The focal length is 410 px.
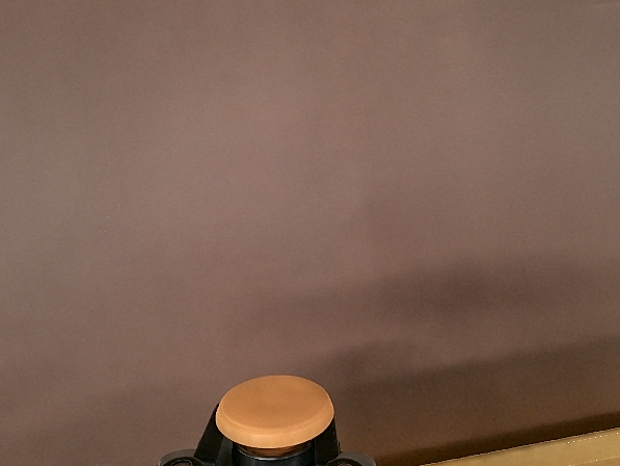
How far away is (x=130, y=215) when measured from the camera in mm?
240

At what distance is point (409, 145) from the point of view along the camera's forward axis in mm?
245

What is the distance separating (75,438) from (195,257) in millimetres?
128

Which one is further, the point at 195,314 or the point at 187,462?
the point at 195,314

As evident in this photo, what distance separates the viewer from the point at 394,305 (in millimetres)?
245

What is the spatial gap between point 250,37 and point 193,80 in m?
0.043

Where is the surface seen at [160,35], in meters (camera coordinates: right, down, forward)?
(-0.089, -0.117, 0.240)

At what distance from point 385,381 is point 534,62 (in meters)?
0.212

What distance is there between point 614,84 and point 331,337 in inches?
9.05

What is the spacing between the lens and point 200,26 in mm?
241

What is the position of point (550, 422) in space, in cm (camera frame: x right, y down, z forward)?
(14.6, 11.5, 24.8)

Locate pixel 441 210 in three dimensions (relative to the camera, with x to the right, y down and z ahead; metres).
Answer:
(0.080, -0.013, 0.245)

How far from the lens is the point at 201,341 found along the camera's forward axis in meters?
0.241

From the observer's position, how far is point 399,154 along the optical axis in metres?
0.245

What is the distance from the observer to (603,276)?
249 millimetres

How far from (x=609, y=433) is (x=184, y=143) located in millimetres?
283

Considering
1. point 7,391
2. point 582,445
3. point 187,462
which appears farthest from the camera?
point 7,391

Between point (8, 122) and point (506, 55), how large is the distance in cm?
29.9

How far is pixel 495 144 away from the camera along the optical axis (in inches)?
9.70

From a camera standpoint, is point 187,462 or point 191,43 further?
point 191,43

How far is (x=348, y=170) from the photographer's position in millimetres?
244

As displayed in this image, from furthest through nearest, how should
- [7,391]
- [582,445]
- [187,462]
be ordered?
[7,391]
[582,445]
[187,462]
